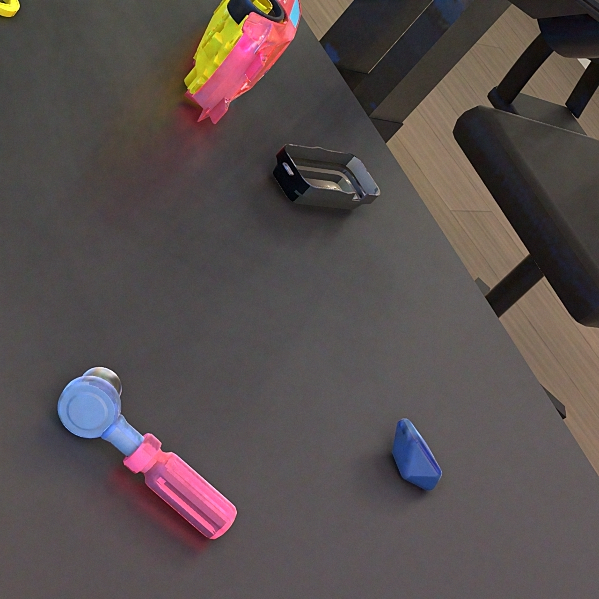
Depth of the black tray at pixel (x=346, y=187) from the viewer? 1395 millimeters.
How far back from the lens is the spot at pixel (x=407, y=375)? 1253 millimeters.
Determine whether the spot at pixel (x=417, y=398) is positioned at a distance of less than 630 millimeters from the camera. No.
What's the distance to the spot at pixel (x=156, y=304) from the camera position? 1091 millimeters.
how far away is the black tray at pixel (x=346, y=187) from the spot at pixel (x=407, y=375) 224 millimeters.
So how far away from us is the spot at pixel (x=577, y=309) in this picture? 2480 millimeters.
If I'm looking through this camera, how far away is the spot at pixel (x=94, y=267)? 1072 millimeters.
